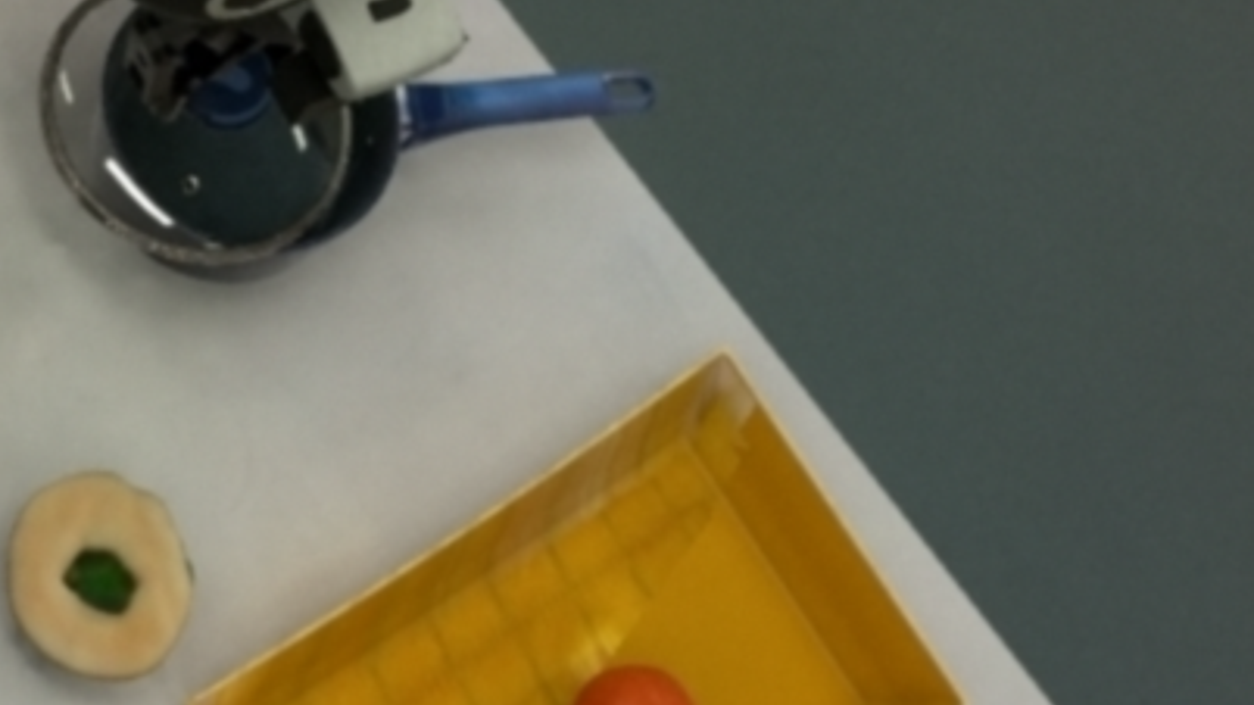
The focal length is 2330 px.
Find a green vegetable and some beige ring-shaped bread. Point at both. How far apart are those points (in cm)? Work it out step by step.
Green vegetable: at (104, 575), depth ≈ 122.2 cm
Beige ring-shaped bread: at (60, 525), depth ≈ 121.3 cm
Gap in the image plane ≈ 3.5 cm
Depth gap = 122.2 - 121.3 = 0.9 cm
Total distance = sqrt(gap in the image plane^2 + depth gap^2) = sqrt(3.5^2 + 0.9^2) = 3.6 cm
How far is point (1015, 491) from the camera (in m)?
2.38
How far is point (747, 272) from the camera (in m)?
2.36
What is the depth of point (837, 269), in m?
2.40
